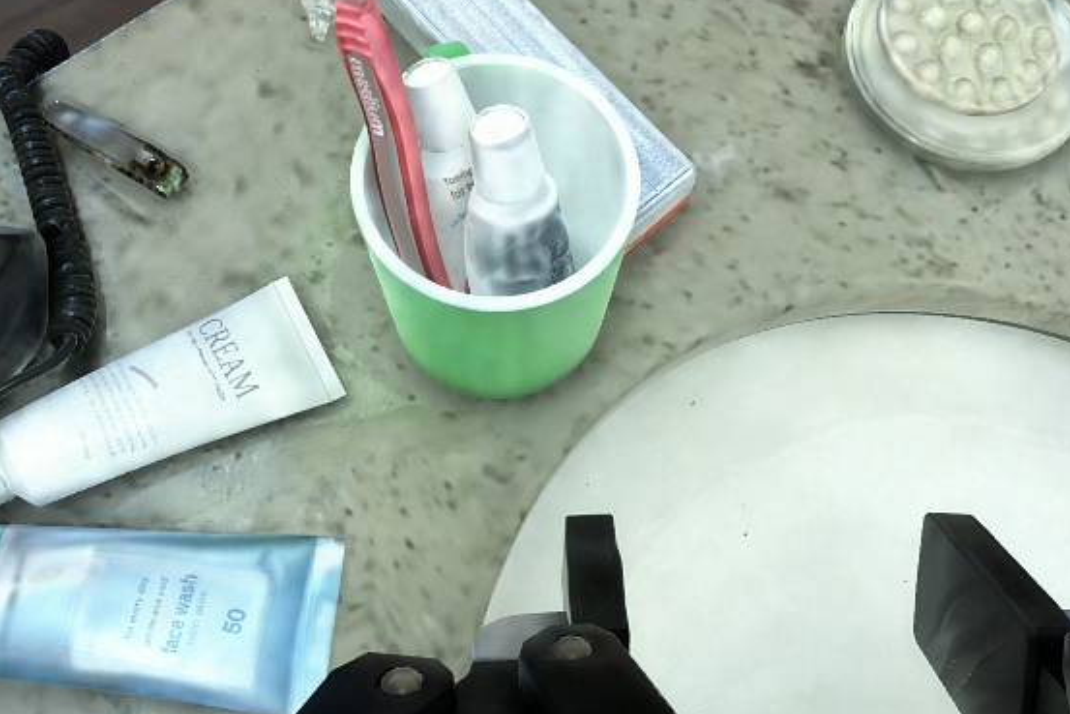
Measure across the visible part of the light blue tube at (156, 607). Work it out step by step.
Actual size ≈ 4.6 cm
Edge pixels: (144, 696), (167, 532)
Apparent size = sqrt((167 - 144)^2 + (696 - 532)^2) = 166 px
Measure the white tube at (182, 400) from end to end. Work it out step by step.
Actual size ≈ 9.9 cm
Edge pixels: (7, 487), (316, 334)
Apparent size = sqrt((316 - 7)^2 + (487 - 334)^2) = 345 px
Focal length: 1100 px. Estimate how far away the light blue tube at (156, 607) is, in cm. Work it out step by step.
Depth = focal length * actual size / apparent size = 1100 * 4.6 / 166 = 30.5 cm
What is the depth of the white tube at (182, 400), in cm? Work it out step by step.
Depth = focal length * actual size / apparent size = 1100 * 9.9 / 345 = 31.6 cm
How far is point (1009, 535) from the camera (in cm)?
45.1
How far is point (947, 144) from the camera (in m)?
0.386
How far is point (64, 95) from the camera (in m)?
0.391
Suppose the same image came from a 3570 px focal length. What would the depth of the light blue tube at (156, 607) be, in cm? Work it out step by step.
Depth = focal length * actual size / apparent size = 3570 * 4.6 / 166 = 98.9 cm
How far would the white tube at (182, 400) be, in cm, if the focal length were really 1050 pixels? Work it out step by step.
Depth = focal length * actual size / apparent size = 1050 * 9.9 / 345 = 30.1 cm
